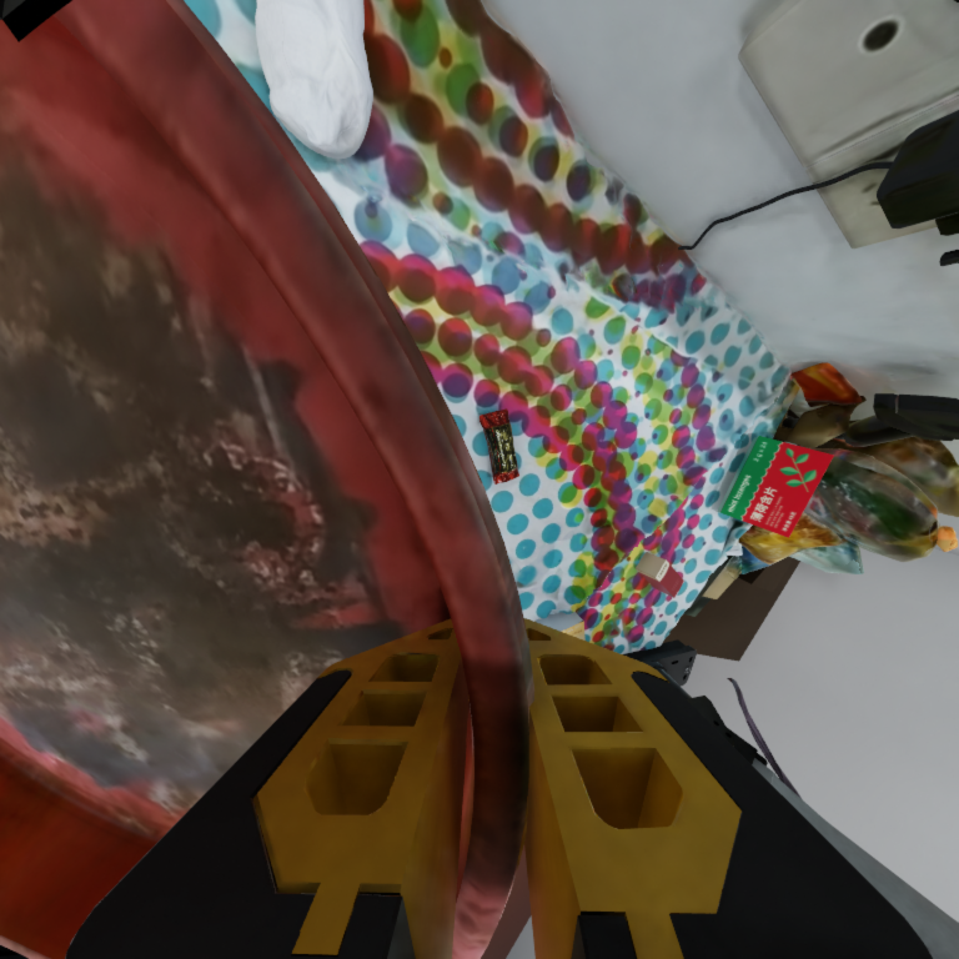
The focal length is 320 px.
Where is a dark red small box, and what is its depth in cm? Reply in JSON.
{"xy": [659, 572], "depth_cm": 40.7}
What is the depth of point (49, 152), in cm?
7.4
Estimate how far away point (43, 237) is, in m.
0.08
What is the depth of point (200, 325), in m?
0.08
